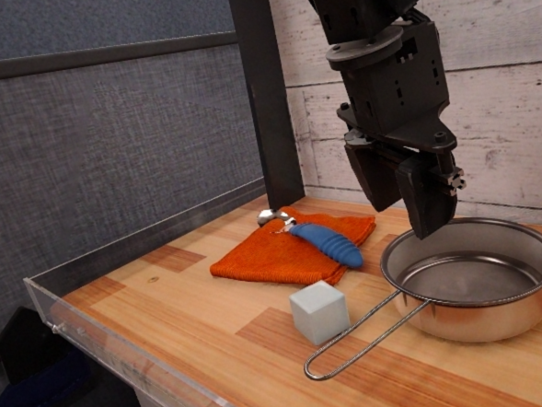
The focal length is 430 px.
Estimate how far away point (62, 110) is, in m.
0.362
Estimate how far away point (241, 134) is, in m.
0.512
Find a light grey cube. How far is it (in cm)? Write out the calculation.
Location: (322, 322)
Endpoints: (307, 286), (333, 336)
Apparent span = √((333 - 307)² + (336 - 286)²) = 56 px
Real span ≈ 3.2 cm
Distance from the camera = focal length × real span / apparent span = 430 × 3.2 / 56 = 24.6 cm
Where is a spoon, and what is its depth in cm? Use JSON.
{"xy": [328, 239], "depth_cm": 32.1}
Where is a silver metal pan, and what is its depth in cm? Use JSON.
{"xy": [441, 275], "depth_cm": 28.2}
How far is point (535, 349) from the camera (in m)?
0.210
